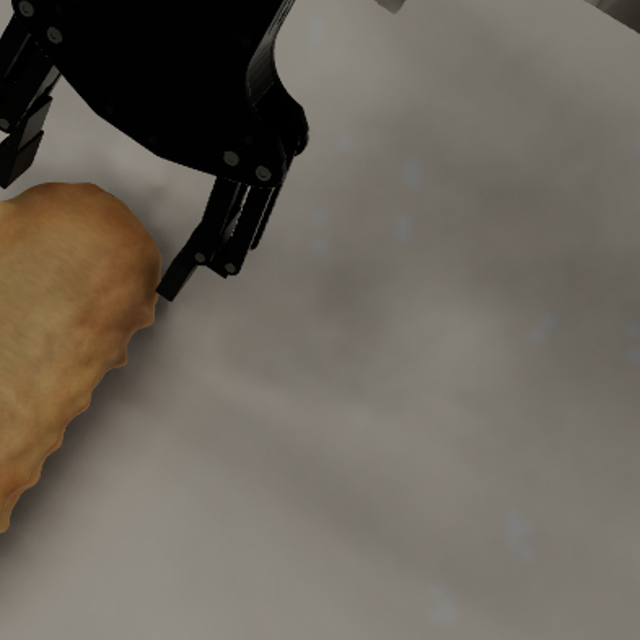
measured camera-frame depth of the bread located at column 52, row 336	32 cm
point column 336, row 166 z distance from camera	39 cm
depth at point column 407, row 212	39 cm
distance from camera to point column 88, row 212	33 cm
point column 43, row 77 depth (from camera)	29 cm
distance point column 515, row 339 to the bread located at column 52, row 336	18 cm
